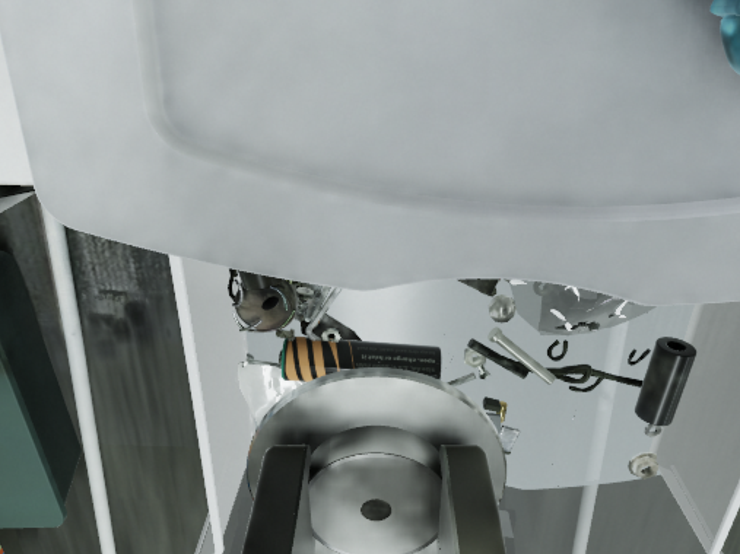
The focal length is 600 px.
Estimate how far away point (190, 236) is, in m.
0.112
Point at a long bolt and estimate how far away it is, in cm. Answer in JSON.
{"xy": [511, 349], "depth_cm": 18.3}
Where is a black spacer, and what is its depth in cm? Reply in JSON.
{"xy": [661, 379], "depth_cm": 18.7}
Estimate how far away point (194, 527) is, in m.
1.577
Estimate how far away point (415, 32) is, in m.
0.098
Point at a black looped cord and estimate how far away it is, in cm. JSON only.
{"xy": [588, 369], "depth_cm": 19.3}
